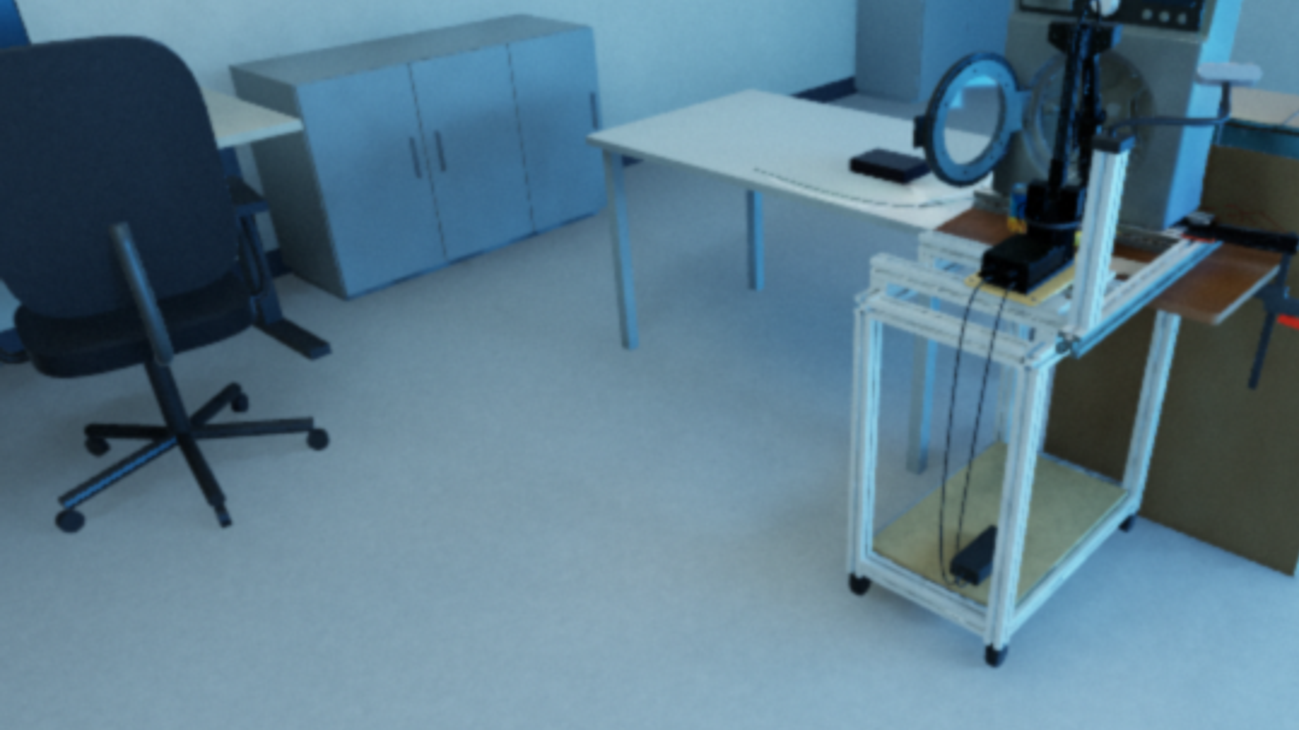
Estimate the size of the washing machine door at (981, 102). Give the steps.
True size ~ 25.3 cm
Edges: (935, 175), (1007, 62)
Size in the image = sqrt((1007 - 935)**2 + (175 - 62)**2) = 134 px
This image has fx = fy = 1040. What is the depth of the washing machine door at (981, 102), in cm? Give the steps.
Depth = focal length * true size / size in the image = 1040 * 25.3 / 134 = 196.4 cm
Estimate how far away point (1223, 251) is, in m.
1.99
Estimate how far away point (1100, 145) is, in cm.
148.5
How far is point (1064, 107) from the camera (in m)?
1.67
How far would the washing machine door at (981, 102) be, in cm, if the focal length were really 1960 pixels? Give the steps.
Depth = focal length * true size / size in the image = 1960 * 25.3 / 134 = 370.1 cm
